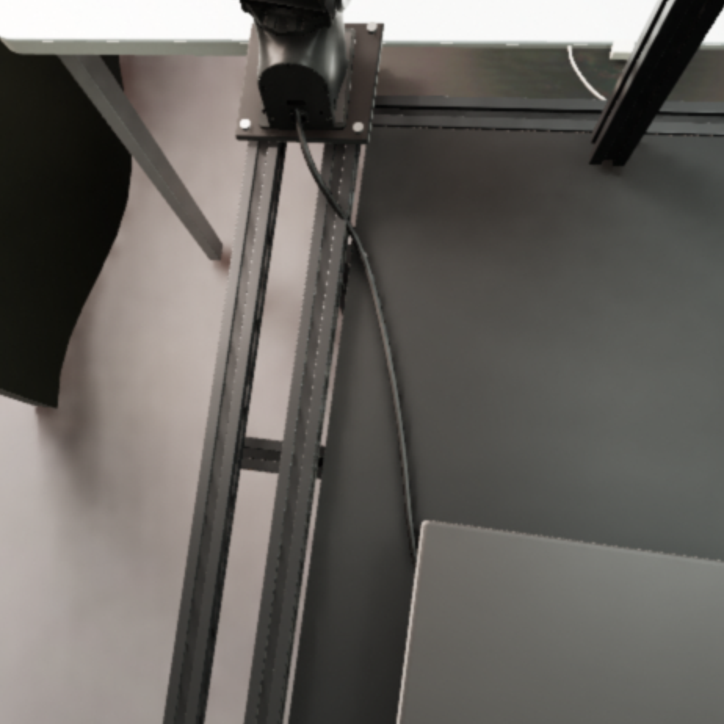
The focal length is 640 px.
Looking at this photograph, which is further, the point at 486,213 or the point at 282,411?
the point at 282,411

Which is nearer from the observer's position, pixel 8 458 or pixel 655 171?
pixel 655 171

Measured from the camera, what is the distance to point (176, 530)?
1318mm

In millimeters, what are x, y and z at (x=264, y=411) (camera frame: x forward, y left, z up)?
(1372, 220, -117)

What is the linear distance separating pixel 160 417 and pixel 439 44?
0.964 m

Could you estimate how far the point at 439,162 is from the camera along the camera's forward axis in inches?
25.25

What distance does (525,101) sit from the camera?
2.155 feet

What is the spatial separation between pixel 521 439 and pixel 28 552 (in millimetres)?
1215

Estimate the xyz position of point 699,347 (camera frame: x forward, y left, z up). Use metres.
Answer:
(0.586, -0.277, 0.004)

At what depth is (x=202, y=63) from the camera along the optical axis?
5.187 feet

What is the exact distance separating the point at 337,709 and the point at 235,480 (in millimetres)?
222

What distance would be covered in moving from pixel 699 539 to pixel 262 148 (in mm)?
514

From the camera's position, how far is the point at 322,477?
0.575 metres

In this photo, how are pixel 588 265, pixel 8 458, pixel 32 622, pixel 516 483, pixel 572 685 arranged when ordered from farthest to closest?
pixel 8 458
pixel 32 622
pixel 588 265
pixel 516 483
pixel 572 685

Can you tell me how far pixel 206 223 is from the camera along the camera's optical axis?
1.347 m

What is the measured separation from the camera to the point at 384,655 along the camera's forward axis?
21.01 inches

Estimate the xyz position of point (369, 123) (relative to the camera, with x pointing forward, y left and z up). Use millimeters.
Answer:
(619, 1, 204)

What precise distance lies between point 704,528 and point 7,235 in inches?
46.23

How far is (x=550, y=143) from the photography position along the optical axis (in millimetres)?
639

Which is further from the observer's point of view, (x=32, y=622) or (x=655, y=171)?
(x=32, y=622)

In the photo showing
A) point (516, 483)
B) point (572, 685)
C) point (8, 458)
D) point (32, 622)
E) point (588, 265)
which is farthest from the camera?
point (8, 458)

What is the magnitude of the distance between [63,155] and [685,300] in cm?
116.6

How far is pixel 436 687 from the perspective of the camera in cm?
46.3
